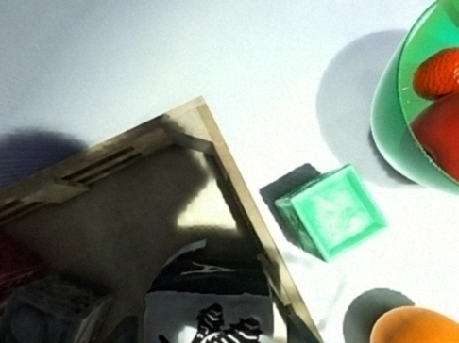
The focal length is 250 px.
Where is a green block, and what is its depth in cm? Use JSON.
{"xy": [314, 205], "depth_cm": 18.7}
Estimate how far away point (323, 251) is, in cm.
18.1
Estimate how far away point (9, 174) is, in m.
0.244
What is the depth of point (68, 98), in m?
0.248
